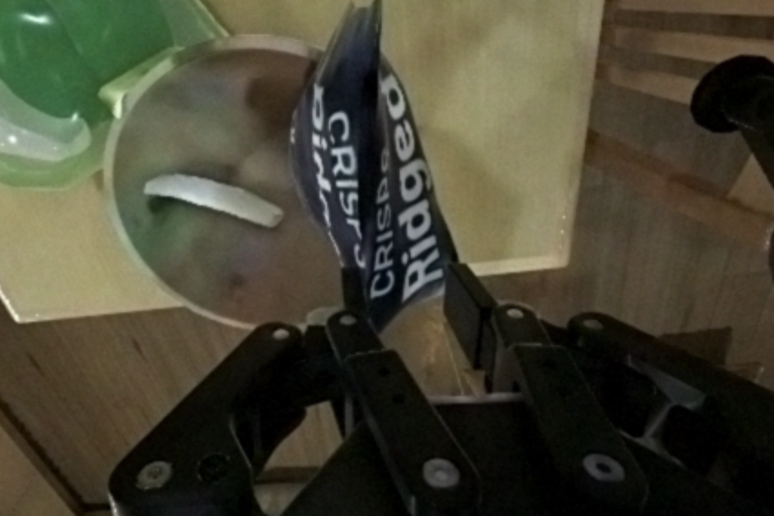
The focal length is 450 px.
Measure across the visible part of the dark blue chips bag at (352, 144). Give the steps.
Actual size ~ 15.7 cm
Edges: (325, 51), (402, 310)
Size in pixels = sqrt((402 - 325)**2 + (310 - 51)**2) = 270 px
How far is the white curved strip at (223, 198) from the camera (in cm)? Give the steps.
Actual size ~ 14.6 cm
Edges: (152, 179), (283, 214)
Size in pixels = sqrt((283 - 152)**2 + (214 - 179)**2) = 136 px
Distance from the camera = focal length * actual size / size in pixels = 450 * 14.6 / 136 = 48.3 cm
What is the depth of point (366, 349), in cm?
11.0
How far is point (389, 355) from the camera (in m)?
0.101
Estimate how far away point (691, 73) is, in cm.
113.9
